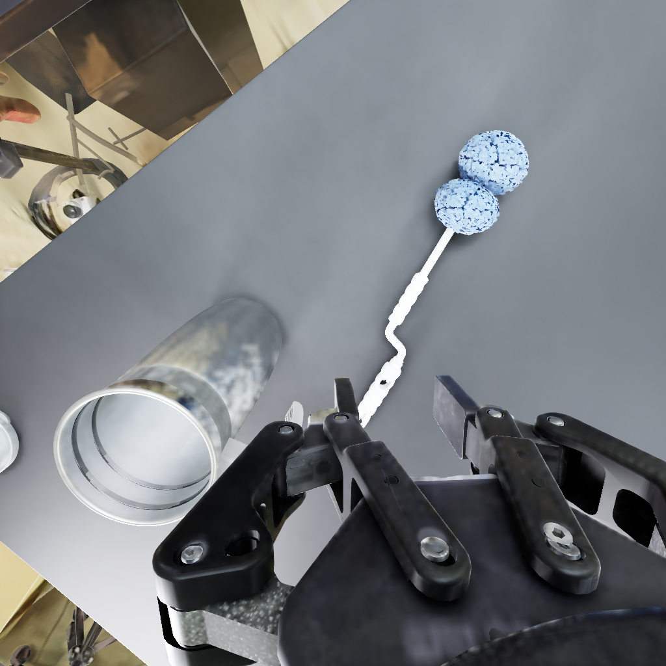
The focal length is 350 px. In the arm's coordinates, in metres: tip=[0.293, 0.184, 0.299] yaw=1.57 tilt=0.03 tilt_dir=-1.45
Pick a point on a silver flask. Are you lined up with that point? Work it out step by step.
Silver flask: at (216, 365)
Spot straight below the gripper: (355, 303)
Error right in the picture ~ -0.103 m
Error up in the picture ~ -0.006 m
Picture right, in the arm's axes = (cos(yaw), sin(yaw)) = (cos(1.57), sin(1.57)) = (0.001, 1.000)
Picture up, in the arm's axes = (-sin(yaw), cos(yaw)) = (-1.000, 0.001)
Move = error right * picture right + error up * picture up = -0.103 * (0.001, 1.000) + (-0.006) * (-1.000, 0.001) = (0.006, -0.103) m
Goal = tip + move = (0.293, 0.184) + (0.006, -0.103) = (0.299, 0.081) m
Length of the move = sqrt(0.006**2 + (-0.103)**2) = 0.103 m
Lined up (within 0.02 m)? 0.103 >= 0.02, so no
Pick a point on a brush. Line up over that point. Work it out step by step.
Brush: at (482, 176)
Spot straight below the gripper: (355, 303)
Error right in the picture ~ 0.107 m
Error up in the picture ~ 0.123 m
Picture right, in the arm's axes = (cos(yaw), sin(yaw)) = (cos(1.57), sin(1.57)) = (0.001, 1.000)
Picture up, in the arm's axes = (-sin(yaw), cos(yaw)) = (-1.000, 0.001)
Move = error right * picture right + error up * picture up = 0.107 * (0.001, 1.000) + 0.123 * (-1.000, 0.001) = (-0.123, 0.107) m
Goal = tip + move = (0.293, 0.184) + (-0.123, 0.107) = (0.170, 0.291) m
Length of the move = sqrt((-0.123)**2 + 0.107**2) = 0.163 m
Lined up to begin with (within 0.02 m)? 0.163 >= 0.02, so no
